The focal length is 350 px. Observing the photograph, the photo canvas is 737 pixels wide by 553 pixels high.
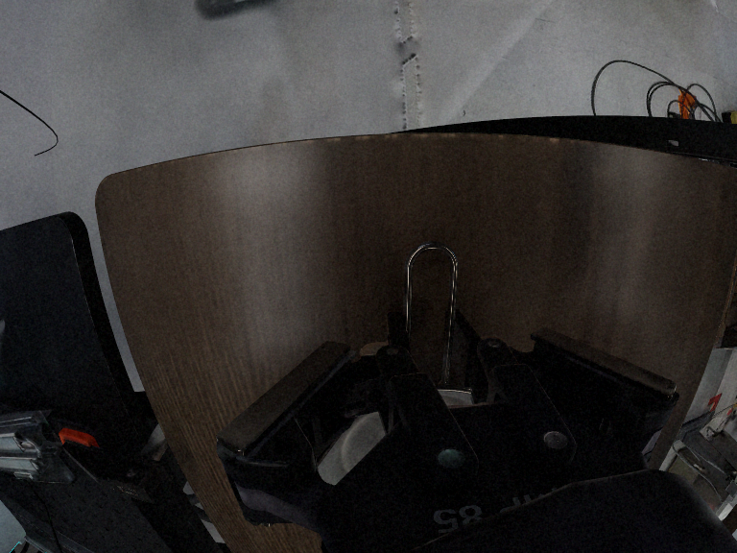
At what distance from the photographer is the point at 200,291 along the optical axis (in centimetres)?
17.4

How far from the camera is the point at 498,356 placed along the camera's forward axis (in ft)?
0.376

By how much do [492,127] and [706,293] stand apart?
0.254m

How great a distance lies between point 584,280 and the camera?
0.577ft

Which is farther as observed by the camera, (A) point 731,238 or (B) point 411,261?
(A) point 731,238

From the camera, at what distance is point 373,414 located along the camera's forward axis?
7.50 inches

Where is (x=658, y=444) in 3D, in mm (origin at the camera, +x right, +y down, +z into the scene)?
(277, 160, 229)

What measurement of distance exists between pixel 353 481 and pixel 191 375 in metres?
0.161

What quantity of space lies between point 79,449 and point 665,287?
1.436ft

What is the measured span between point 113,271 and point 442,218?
186 millimetres

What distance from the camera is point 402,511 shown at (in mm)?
60

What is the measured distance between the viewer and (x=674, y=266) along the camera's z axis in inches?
6.86

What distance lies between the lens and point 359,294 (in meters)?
0.176

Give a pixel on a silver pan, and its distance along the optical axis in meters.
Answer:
[463, 396], 0.174 meters

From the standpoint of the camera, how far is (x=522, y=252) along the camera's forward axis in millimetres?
170

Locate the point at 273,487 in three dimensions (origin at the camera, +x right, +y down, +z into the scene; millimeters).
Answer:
(-23, 51, 73)

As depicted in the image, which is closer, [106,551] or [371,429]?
[371,429]

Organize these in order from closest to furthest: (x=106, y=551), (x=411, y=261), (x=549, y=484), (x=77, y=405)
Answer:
1. (x=549, y=484)
2. (x=411, y=261)
3. (x=77, y=405)
4. (x=106, y=551)
